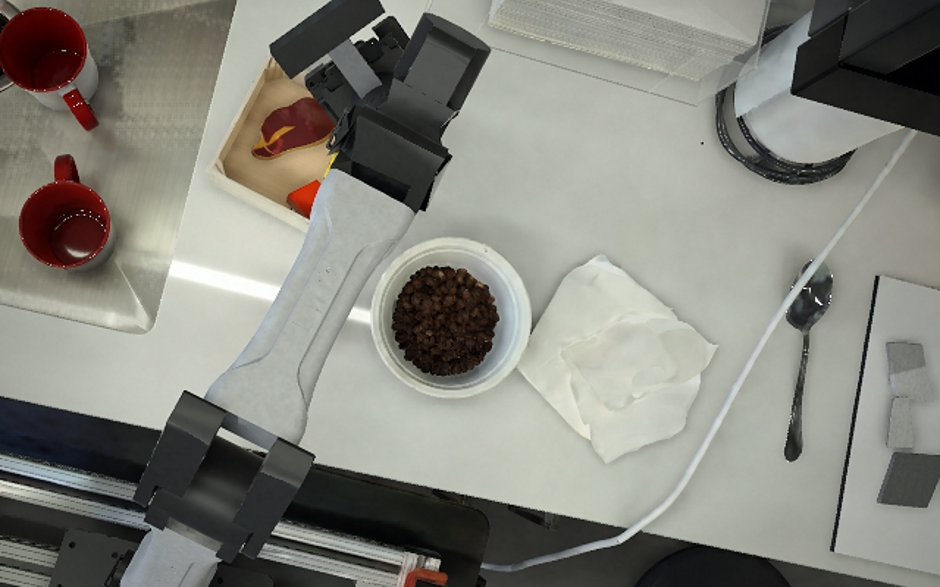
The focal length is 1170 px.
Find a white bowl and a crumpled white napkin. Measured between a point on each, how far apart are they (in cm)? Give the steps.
White bowl: at (485, 270), depth ~ 115.7 cm
Crumpled white napkin: at (585, 360), depth ~ 119.5 cm
Difference across the image ~ 13.7 cm
Depth difference = 119.5 - 115.7 = 3.8 cm
Straight-line distance = sqrt(difference across the image**2 + depth difference**2) = sqrt(13.7**2 + 3.8**2) = 14.2 cm
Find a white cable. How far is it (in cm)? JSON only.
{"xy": [730, 396], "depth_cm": 115.4}
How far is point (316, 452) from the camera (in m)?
1.147
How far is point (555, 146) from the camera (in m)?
1.215
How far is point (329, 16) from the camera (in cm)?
88.7
